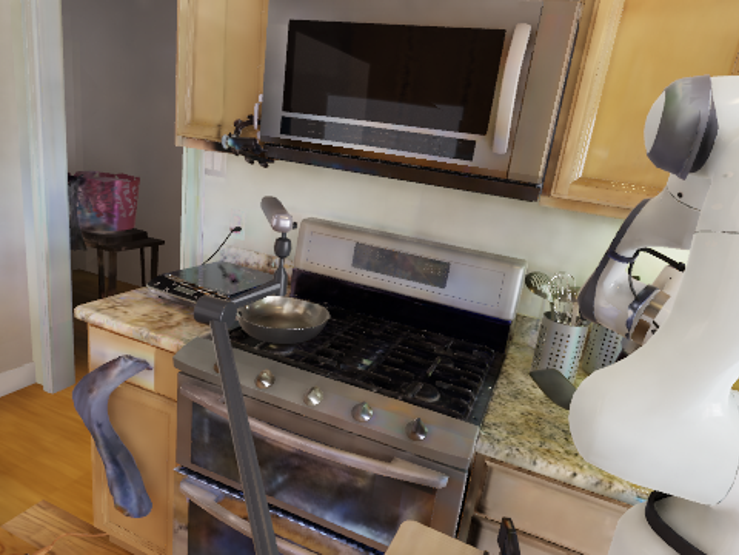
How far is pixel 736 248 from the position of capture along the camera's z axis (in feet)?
1.36

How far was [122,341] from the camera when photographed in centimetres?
140.0

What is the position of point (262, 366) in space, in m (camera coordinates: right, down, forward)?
(-0.262, 0.217, 1.198)

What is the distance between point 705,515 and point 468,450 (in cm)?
55.5

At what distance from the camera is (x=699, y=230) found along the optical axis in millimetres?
456

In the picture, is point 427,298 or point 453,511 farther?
point 427,298

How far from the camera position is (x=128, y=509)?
140.8cm

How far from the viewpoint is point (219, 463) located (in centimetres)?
126.3

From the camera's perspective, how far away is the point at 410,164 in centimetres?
127.5

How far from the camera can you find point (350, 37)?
120.8 cm

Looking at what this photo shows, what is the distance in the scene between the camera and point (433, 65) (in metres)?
1.15

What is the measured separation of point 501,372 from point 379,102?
2.618 feet

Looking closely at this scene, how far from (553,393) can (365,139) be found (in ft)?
2.50

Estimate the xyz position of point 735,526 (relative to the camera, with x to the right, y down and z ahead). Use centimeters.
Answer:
(32.4, 22.1, 43.2)

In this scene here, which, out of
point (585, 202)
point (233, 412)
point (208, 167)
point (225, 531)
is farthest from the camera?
point (208, 167)

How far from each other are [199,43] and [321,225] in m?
0.66

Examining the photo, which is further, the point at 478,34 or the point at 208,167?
the point at 208,167
